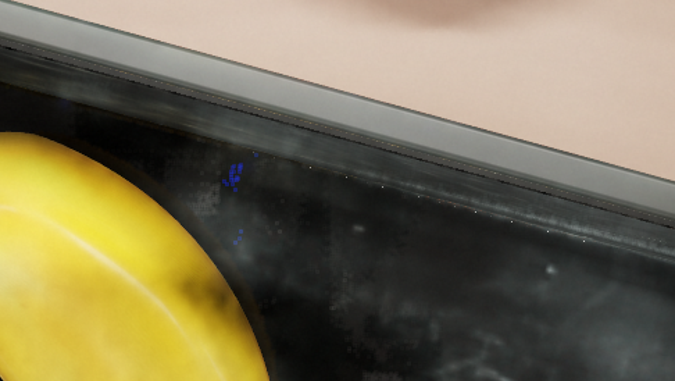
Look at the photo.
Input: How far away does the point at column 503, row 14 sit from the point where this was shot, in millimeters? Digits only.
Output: 197
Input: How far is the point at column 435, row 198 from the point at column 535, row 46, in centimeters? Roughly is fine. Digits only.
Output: 4
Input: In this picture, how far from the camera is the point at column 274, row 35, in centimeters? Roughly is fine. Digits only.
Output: 19
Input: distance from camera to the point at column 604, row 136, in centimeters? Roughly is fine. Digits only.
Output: 20
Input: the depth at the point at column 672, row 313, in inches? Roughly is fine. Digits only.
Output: 8
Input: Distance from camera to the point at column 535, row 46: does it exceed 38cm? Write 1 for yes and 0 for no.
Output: 0
